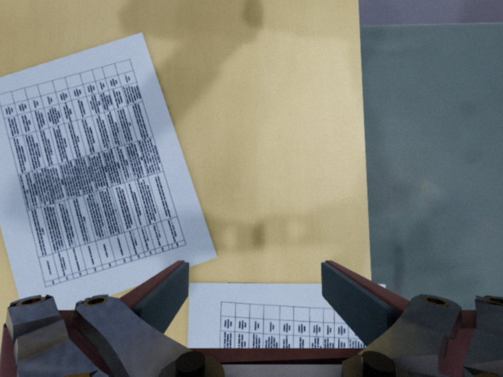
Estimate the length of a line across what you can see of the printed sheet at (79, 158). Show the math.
Actual size ≈ 27.9 cm
Endpoints: (49, 62), (122, 291)
Apparent size = √((122 - 49)² + (291 - 62)²) = 240 px
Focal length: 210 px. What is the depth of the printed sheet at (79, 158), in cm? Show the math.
Depth = focal length · actual size / apparent size = 210 · 27.9 / 240 = 24.4 cm
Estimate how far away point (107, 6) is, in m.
0.26
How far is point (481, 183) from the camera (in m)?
0.55
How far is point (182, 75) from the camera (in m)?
0.25
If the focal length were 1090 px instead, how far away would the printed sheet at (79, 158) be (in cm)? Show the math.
Depth = focal length · actual size / apparent size = 1090 · 27.9 / 240 = 126.7 cm
